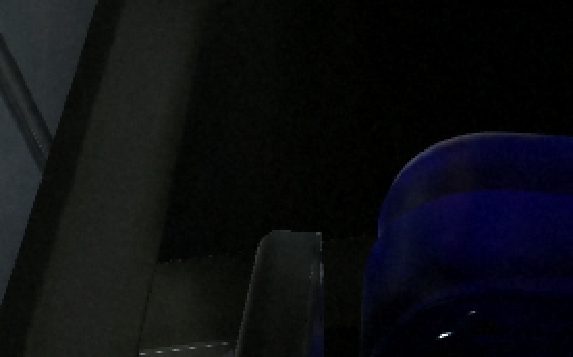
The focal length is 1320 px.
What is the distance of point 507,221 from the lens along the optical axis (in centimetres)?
15.4

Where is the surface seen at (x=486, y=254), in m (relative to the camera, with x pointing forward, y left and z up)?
(0.150, -0.023, -0.009)

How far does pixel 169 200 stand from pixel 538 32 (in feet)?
0.872

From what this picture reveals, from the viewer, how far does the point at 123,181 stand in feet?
0.769

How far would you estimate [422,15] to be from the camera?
463 millimetres

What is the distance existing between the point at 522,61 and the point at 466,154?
1.044 feet

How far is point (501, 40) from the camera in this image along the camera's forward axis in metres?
0.468

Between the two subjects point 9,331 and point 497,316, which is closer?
point 497,316

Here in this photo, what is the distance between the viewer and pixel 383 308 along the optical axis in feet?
0.509

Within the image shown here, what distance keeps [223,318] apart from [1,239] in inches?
1.66

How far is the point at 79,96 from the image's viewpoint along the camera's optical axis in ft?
0.841

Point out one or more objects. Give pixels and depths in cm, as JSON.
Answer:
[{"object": "blue container", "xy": [559, 156], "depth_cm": 16.3}]

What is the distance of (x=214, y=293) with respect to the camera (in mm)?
209

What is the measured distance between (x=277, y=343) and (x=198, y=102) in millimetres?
128

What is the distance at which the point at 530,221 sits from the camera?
0.505 feet

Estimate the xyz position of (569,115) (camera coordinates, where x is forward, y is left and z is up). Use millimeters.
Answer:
(489, -107, 24)
